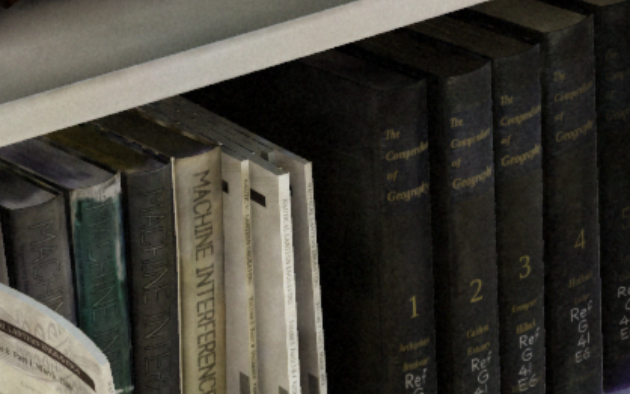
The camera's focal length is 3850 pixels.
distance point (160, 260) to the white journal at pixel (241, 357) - 0.1 m
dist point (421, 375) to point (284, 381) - 0.1 m
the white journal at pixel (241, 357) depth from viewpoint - 2.5 m
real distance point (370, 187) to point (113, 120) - 0.2 m
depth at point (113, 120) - 2.5 m
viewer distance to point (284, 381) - 2.5 m
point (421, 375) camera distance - 2.5 m
